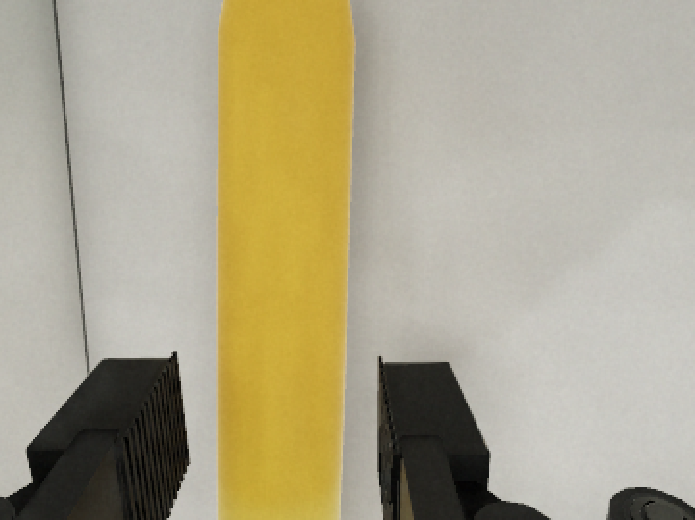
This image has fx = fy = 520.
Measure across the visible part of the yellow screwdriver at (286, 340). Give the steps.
True size ≈ 1.8 cm
Opposite edges: (215, 340), (346, 341)
Apparent size = sqrt((346 - 215)^2 + (341 - 340)^2) = 131 px
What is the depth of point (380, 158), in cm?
7.6
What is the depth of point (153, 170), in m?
0.098
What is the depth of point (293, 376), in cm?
6.7
